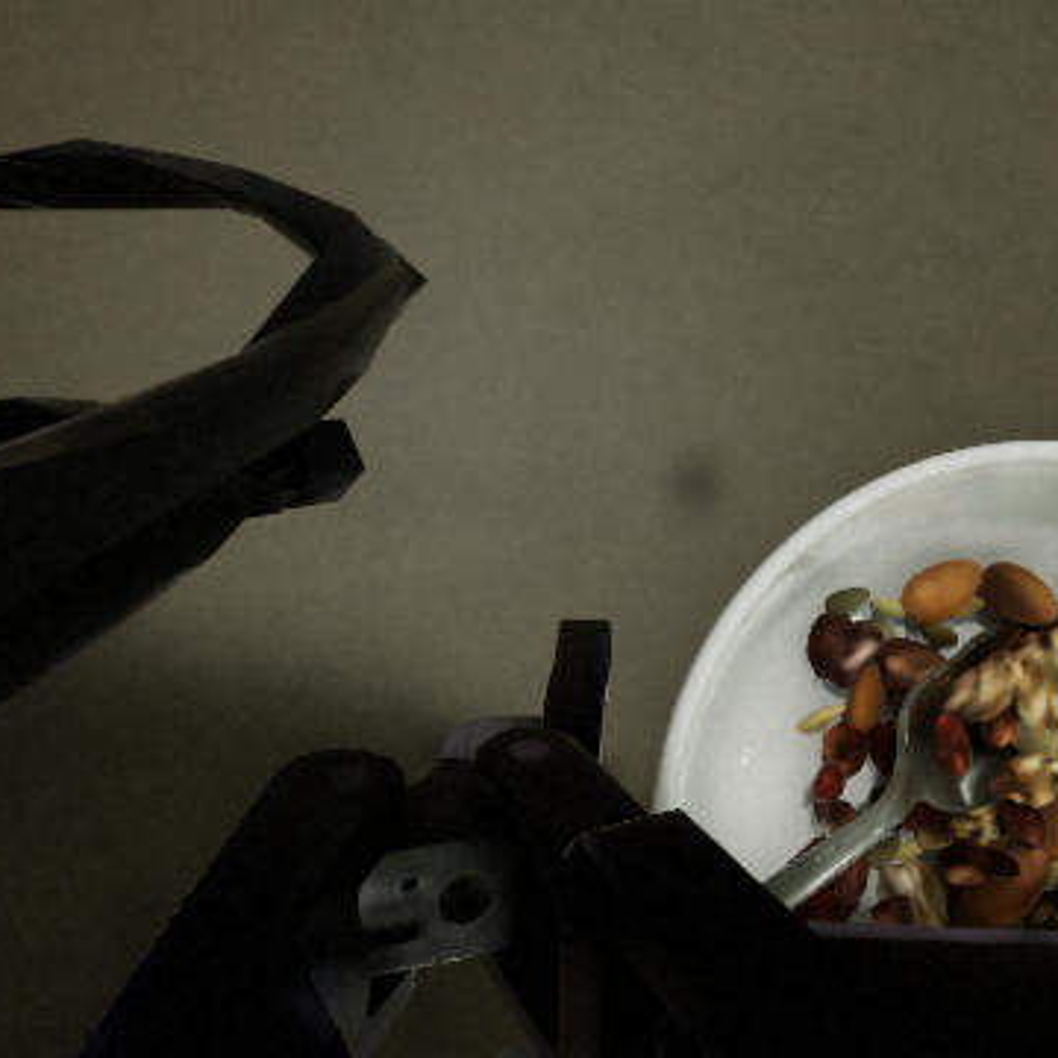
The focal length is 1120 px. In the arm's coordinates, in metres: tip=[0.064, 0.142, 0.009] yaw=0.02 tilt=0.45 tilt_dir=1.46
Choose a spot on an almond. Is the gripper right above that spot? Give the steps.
Almond: pixel (1027, 606)
Where the gripper would land: (742, 661)
Offset right in the picture ≈ 0.063 m
Offset up in the picture ≈ 0.014 m
Picture right, in the arm's axes = (cos(yaw), sin(yaw)) = (cos(0.02), sin(0.02)) = (1.000, 0.020)
Picture up, in the arm's axes = (-sin(yaw), cos(yaw)) = (-0.020, 1.000)
Move = offset right × picture right + offset up × picture up = 0.063 × (1.000, 0.020) + 0.014 × (-0.020, 1.000) = (0.063, 0.015) m
New position = tip + move = (0.064, 0.142) + (0.063, 0.015) = (0.127, 0.157) m
Length of the move = √(0.063² + 0.015²) = 0.065 m
Lined up (within 0.02 m)? 0.065 ≥ 0.02, so no
